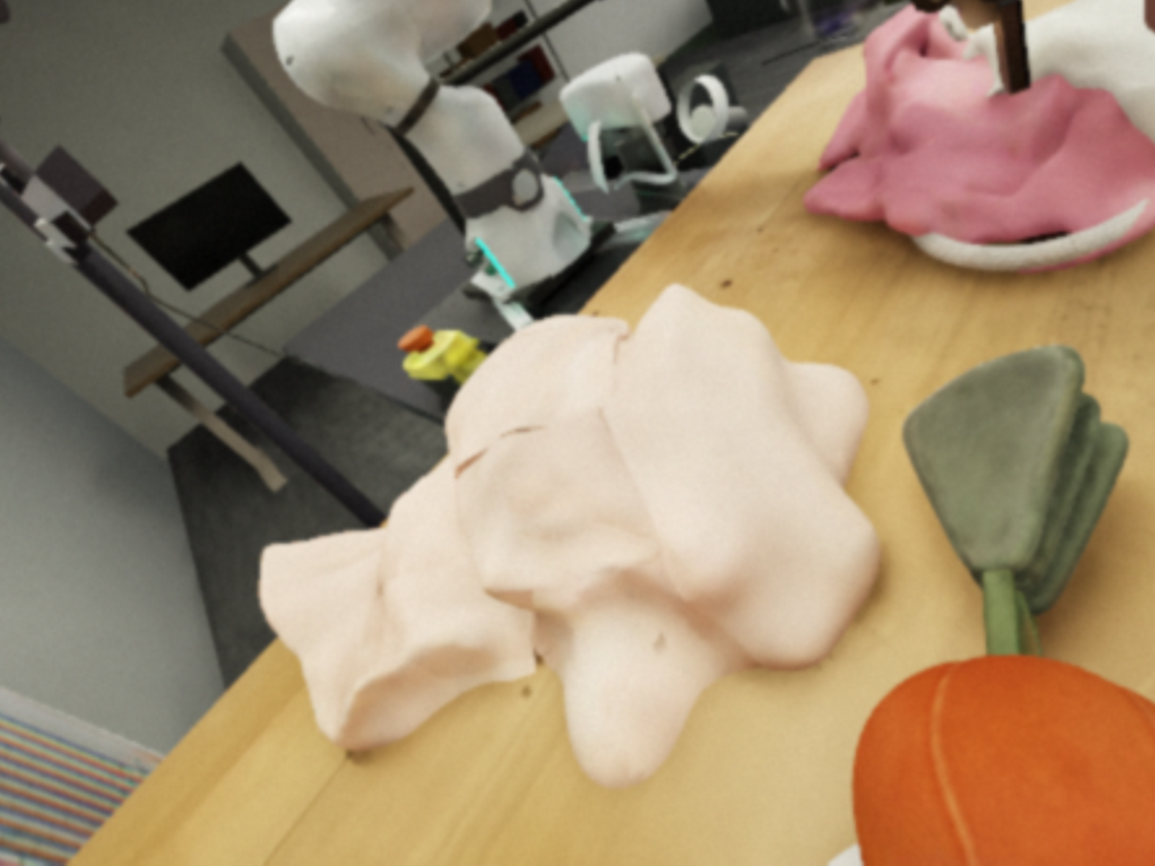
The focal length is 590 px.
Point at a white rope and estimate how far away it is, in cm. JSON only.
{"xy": [966, 258], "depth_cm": 34.4}
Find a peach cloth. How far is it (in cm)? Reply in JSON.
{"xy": [589, 537], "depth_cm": 24.8}
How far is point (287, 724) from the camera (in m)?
0.335
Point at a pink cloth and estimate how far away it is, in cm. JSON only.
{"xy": [1073, 149], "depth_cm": 33.1}
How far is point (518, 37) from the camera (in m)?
1.014
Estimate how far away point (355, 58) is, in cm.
60.9
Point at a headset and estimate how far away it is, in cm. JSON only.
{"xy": [597, 105], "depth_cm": 78.3}
